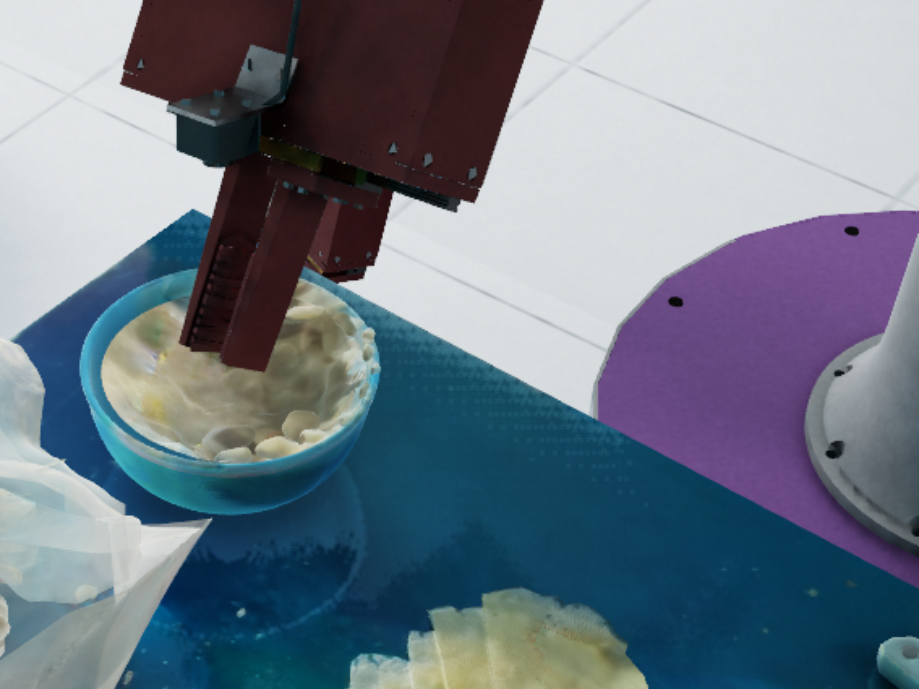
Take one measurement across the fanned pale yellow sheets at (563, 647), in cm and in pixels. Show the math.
Actual size: about 5.5 cm
Opposite edges: (489, 658), (625, 639)
Size in pixels = sqrt((625 - 489)^2 + (658 - 639)^2) = 137 px
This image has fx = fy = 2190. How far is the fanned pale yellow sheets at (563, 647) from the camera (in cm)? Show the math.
Depth = focal length * actual size / size in pixels = 2190 * 5.5 / 137 = 87.9 cm
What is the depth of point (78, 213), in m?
2.259
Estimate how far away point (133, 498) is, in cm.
89.9
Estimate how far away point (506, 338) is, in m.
2.136
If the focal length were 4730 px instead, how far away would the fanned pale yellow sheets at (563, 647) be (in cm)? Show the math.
Depth = focal length * actual size / size in pixels = 4730 * 5.5 / 137 = 189.9 cm
